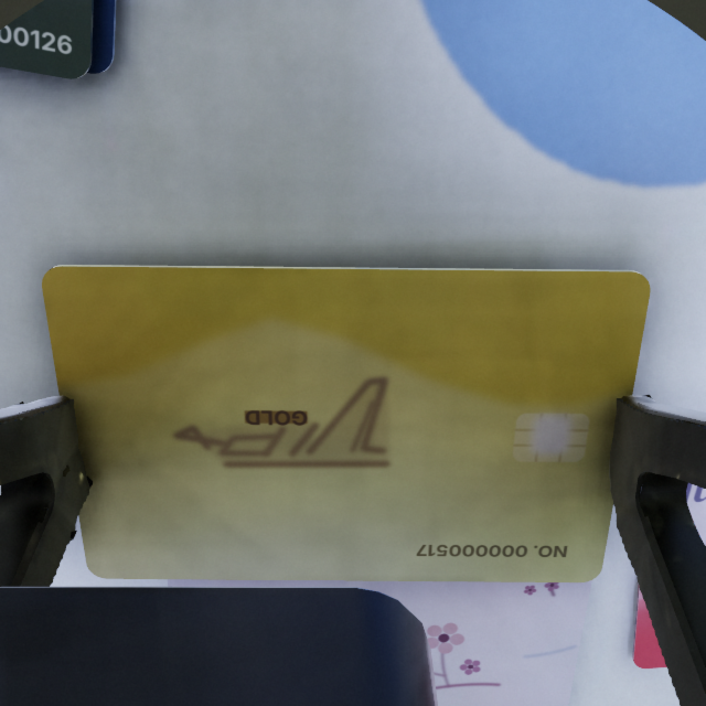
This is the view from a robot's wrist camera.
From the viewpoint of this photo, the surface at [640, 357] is 5.3 inches away.
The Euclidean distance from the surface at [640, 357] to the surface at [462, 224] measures 1.6 inches.
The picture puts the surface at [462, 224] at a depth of 4.9 inches.
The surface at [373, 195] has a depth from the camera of 4.8 inches.
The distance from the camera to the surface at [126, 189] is 4.8 inches.
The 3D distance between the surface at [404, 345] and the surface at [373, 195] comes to 1.1 inches.
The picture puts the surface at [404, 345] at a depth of 4.3 inches.
